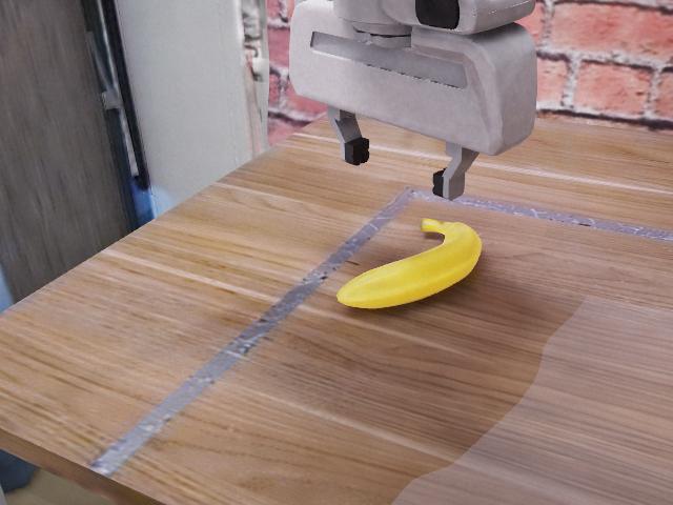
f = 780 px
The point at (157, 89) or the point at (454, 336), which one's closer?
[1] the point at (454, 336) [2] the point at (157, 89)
1
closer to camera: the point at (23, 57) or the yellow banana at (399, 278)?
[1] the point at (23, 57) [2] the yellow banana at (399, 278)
2
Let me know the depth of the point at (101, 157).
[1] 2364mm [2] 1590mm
1
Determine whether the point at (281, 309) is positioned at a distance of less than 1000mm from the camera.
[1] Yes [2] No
1
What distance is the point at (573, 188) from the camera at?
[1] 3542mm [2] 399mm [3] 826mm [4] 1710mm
3
